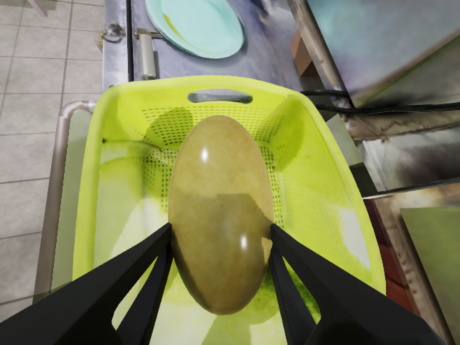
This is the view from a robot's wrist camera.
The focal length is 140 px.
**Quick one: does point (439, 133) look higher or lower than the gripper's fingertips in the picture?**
In the picture, point (439, 133) appears higher than the gripper's fingertips.

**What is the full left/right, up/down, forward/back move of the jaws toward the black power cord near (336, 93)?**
Approximately 15.8 cm to the right, 10.1 cm up and 13.6 cm forward.

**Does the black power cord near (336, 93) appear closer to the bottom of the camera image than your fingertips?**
No.

